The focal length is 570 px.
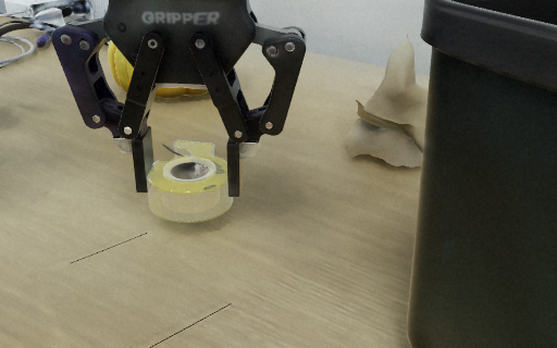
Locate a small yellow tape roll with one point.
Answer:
(192,201)

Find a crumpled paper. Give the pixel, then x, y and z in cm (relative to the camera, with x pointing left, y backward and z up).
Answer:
(388, 114), at (-9.0, -46.0, 4.8)

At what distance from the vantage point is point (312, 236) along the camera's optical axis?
35.8cm

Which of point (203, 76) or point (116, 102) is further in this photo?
point (116, 102)

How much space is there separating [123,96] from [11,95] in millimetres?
113

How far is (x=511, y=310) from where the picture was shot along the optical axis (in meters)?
0.189

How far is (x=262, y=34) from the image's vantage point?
30.9 centimetres

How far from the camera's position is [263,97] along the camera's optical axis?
1.955 ft

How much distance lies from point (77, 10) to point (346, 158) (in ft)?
1.934

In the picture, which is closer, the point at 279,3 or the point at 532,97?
the point at 532,97

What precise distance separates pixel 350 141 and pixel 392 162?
4.7 cm

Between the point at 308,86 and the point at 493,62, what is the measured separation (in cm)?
47.2

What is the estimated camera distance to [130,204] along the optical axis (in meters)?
0.387

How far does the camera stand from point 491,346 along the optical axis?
20.2 cm

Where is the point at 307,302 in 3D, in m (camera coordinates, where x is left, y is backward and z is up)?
(-0.015, -0.300, -0.068)

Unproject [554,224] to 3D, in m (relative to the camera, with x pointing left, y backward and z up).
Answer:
(-0.081, -0.166, -0.015)

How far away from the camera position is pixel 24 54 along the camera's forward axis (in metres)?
0.692

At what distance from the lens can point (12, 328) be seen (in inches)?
10.89

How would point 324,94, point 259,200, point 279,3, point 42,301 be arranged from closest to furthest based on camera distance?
point 42,301 < point 259,200 < point 324,94 < point 279,3
